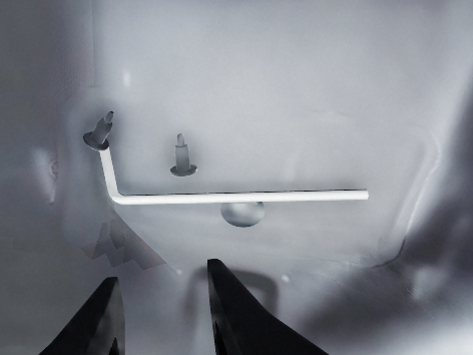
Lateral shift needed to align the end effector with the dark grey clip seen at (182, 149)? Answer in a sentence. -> The lateral offset of the dark grey clip seen at (182, 149) from the gripper fingertips is 0.9 cm to the right.
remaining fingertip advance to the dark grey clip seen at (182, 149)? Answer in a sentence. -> To be level with the dark grey clip seen at (182, 149), the gripper must still advance 8.0 cm.
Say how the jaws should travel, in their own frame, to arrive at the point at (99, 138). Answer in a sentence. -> From the current fingertip position, the point at (99, 138) is reached by moving 2.5 cm to the left, 0.4 cm up and 8.7 cm forward.
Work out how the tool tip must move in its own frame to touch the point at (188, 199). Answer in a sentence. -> In the end effector's own frame, reaching the point at (188, 199) takes a move of 1.2 cm to the right, 2.5 cm down and 8.3 cm forward.
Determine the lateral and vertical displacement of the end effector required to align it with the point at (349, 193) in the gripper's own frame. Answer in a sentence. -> The alignment correction needed for the point at (349, 193) in the gripper's own frame is 7.8 cm to the right and 1.6 cm down.
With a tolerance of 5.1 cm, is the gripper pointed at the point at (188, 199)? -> yep
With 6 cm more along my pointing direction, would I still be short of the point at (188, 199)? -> yep
